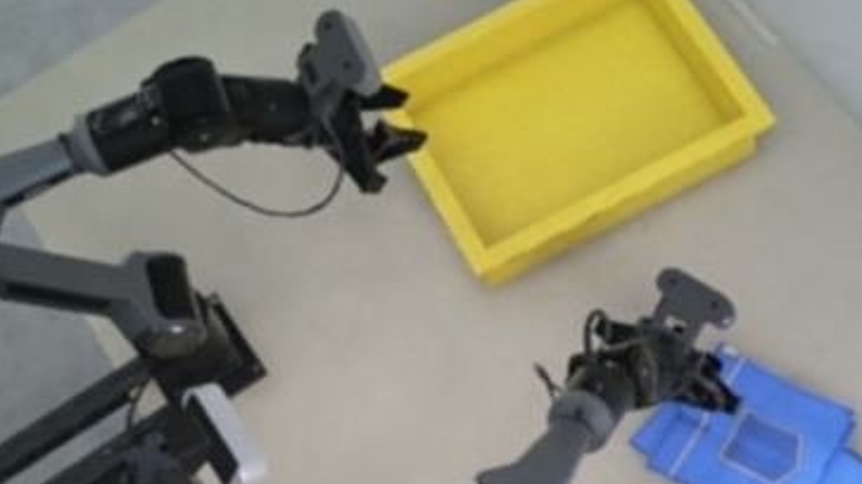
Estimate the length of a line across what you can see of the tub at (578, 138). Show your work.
Actual span ≈ 36.2 cm
Edge pixels: (424, 184), (714, 35)
Span in the image = sqrt((714 - 424)^2 + (184 - 35)^2) = 326 px
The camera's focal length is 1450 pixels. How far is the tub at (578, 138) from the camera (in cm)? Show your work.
Distance = focal length * actual span / span in the image = 1450 * 36.2 / 326 = 161.0 cm
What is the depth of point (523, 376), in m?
1.584
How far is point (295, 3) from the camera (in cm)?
180.9
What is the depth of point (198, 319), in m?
1.483
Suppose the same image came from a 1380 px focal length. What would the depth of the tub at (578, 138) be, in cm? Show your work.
Distance = focal length * actual span / span in the image = 1380 * 36.2 / 326 = 153.2 cm
